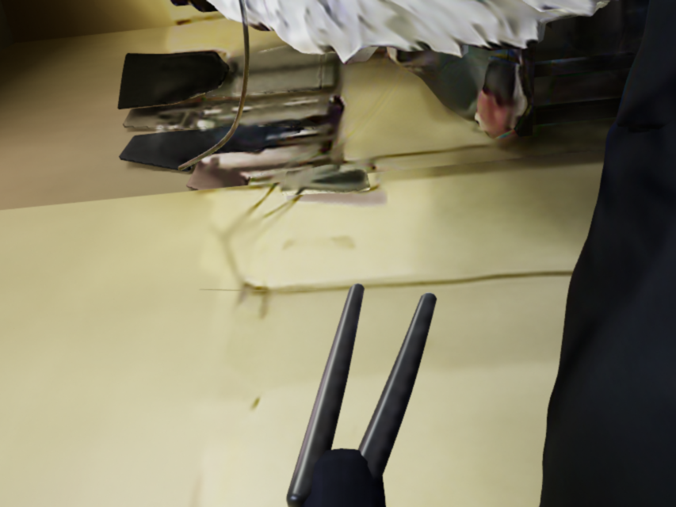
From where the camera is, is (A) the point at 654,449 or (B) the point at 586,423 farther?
(B) the point at 586,423

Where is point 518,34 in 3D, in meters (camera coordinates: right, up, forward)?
(0.216, 0.262, 0.826)

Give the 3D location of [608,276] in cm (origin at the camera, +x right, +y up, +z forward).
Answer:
(12.3, -1.1, 31.3)

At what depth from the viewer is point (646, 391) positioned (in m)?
0.25

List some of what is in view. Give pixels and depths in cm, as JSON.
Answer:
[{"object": "thread snips", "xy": [341, 472], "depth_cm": 11.2}]

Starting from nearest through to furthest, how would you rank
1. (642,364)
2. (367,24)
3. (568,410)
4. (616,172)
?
1. (642,364)
2. (616,172)
3. (568,410)
4. (367,24)

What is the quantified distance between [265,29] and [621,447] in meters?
0.78

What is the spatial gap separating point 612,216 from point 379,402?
0.24m

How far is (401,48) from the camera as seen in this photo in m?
0.90

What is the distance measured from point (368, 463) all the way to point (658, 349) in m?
0.17

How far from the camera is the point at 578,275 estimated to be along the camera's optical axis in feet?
1.17

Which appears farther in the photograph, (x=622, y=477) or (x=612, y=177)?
(x=612, y=177)

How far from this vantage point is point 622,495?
27.5cm

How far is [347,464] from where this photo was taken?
11.3 centimetres

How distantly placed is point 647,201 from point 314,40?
26.04 inches

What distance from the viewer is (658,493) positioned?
242 mm

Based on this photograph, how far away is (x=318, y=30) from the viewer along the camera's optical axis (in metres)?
0.85

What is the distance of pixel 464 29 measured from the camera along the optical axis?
2.689 ft
